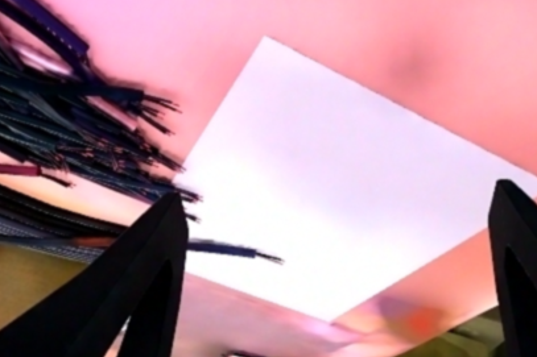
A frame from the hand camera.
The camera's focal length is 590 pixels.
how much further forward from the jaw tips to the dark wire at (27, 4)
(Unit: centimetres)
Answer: 18.0 cm
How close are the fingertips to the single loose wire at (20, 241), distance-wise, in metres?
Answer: 0.418 m
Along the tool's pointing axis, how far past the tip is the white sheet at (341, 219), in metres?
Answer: 0.191 m
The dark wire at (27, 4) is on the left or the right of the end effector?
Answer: left
